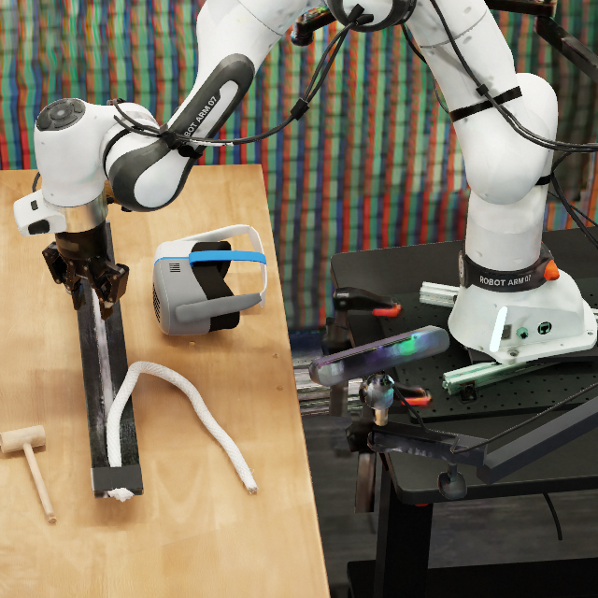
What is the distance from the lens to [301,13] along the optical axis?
10.212 ft

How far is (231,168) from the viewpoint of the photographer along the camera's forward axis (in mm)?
3922

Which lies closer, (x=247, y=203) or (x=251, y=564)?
(x=251, y=564)

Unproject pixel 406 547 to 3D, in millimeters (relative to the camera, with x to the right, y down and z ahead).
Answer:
(170, 392, 3587)

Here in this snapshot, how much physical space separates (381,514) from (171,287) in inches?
20.05

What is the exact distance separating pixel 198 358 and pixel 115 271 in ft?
0.925

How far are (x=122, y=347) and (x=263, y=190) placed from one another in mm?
579

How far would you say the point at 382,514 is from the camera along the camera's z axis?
360.5cm

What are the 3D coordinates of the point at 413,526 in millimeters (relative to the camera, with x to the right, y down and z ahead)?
(179, 357, 3564)

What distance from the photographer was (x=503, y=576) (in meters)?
3.961

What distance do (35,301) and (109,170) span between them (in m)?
0.529

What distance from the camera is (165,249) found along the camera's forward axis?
3.538 m

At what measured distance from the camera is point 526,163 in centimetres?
313.2

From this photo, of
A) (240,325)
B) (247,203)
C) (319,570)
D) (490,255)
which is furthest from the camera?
(247,203)

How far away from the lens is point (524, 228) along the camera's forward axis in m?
3.271

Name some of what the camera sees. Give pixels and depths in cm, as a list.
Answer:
- wooden mallet (19, 436): 325.3 cm
- white rope (201, 406): 334.1 cm
- headset (202, 264): 350.8 cm

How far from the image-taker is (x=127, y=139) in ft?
10.191

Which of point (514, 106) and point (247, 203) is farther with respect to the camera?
point (247, 203)
